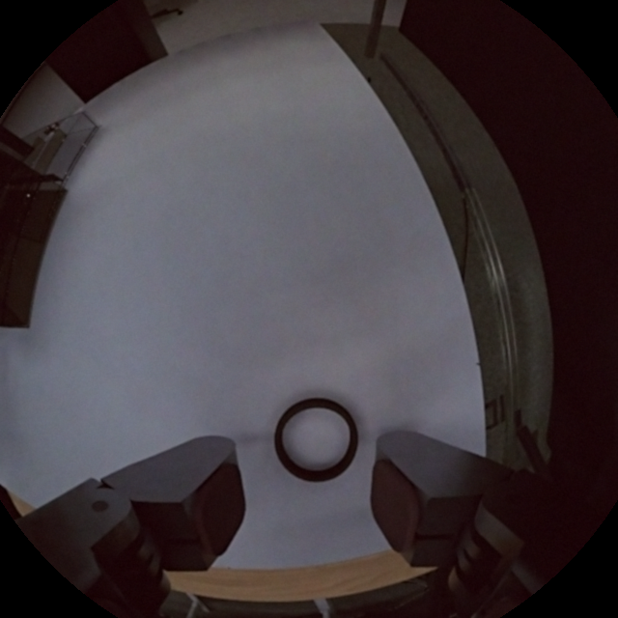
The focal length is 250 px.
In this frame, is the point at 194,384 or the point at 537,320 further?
the point at 537,320

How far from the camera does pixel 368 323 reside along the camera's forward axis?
123 mm

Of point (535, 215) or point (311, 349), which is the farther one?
point (535, 215)

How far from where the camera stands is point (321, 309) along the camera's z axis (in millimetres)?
124

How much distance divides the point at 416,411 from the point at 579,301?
1011 mm

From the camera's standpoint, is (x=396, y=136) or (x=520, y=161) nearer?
(x=396, y=136)

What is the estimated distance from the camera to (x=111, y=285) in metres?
0.126

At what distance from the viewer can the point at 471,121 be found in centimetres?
75.3

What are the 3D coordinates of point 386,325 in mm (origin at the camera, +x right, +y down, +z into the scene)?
(40, 9, 123)

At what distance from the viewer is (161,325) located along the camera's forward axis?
0.124 metres

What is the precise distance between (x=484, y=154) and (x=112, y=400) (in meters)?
1.296

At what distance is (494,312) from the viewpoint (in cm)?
69.5

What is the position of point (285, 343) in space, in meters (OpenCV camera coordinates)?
(-0.012, 0.017, 0.123)

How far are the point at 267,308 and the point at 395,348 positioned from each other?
6.8 centimetres

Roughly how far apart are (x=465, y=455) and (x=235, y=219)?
5.89 inches

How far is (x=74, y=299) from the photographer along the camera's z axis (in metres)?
0.126

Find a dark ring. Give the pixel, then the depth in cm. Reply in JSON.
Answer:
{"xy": [322, 475], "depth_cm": 11.1}

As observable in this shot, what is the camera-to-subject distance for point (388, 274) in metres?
0.125
